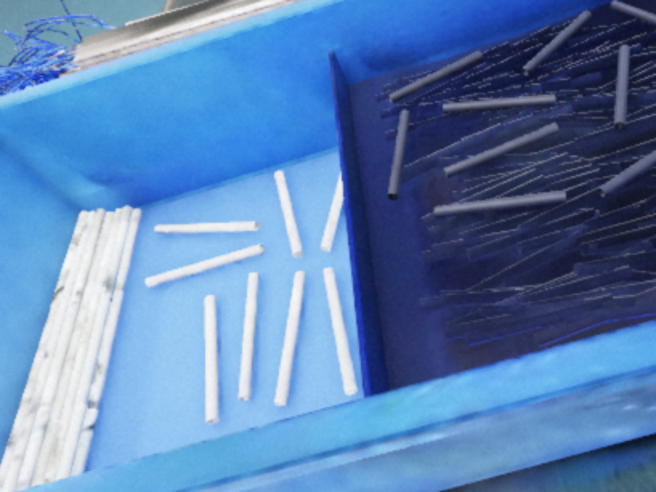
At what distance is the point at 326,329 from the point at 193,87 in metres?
0.135

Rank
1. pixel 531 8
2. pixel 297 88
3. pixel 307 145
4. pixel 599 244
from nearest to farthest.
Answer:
pixel 599 244, pixel 531 8, pixel 297 88, pixel 307 145

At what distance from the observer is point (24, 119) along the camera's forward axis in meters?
0.294

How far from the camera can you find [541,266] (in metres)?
0.179

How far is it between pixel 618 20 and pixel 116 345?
0.290 meters

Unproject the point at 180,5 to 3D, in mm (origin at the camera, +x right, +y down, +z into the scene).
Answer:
(-129, -220, 516)

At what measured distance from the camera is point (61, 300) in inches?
11.96

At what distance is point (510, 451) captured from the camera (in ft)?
0.558

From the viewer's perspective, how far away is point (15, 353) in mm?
282

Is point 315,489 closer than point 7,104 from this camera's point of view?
Yes

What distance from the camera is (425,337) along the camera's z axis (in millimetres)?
182

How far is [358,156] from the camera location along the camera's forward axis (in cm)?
24.5

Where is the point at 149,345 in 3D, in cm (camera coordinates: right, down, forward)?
(-8.0, 4.6, 28.4)

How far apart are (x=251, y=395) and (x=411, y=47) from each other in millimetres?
177

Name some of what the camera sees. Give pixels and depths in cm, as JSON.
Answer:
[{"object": "white tube", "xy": [210, 358], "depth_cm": 25.9}, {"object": "white rod", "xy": [212, 265], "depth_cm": 29.4}]

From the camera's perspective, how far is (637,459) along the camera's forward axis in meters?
0.177

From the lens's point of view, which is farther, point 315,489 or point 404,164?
point 404,164

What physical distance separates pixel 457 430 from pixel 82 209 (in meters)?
0.283
